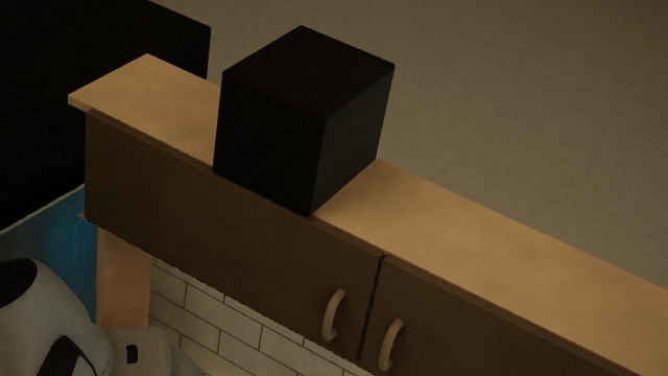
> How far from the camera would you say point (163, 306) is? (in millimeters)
The depth is 1138 millimeters.
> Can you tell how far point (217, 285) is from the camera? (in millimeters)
Estimated at 899 millimeters.
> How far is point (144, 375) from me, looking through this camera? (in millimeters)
Close to 950 millimeters.
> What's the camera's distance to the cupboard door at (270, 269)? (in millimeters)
It's roughly 856 millimeters from the lens.
